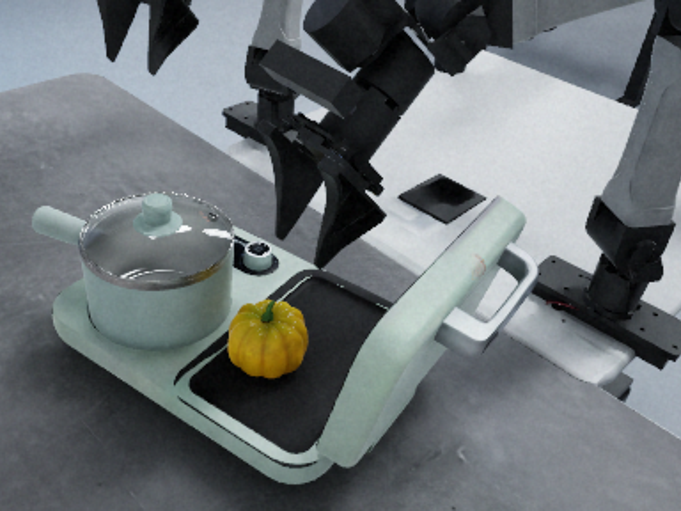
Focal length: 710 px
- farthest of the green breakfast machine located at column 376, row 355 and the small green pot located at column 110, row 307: small green pot
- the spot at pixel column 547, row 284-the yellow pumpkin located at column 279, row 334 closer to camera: yellow pumpkin located at column 279, row 334
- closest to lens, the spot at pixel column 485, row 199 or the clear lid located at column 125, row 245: clear lid located at column 125, row 245
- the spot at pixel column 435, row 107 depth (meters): 1.355
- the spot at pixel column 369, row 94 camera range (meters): 0.622
